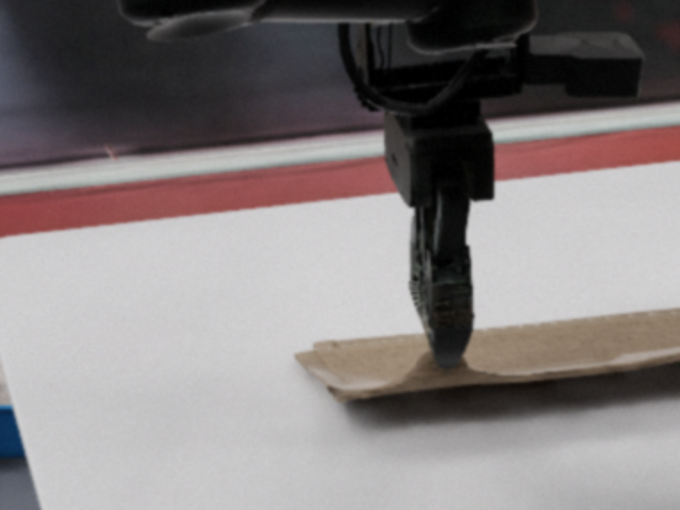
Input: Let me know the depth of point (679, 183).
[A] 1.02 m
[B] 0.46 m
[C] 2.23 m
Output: [C]
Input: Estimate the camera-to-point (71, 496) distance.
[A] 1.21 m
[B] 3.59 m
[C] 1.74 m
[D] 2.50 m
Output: [C]
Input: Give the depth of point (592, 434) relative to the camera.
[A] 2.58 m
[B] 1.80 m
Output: [B]
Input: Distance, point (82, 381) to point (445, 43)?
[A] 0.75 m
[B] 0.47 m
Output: [B]
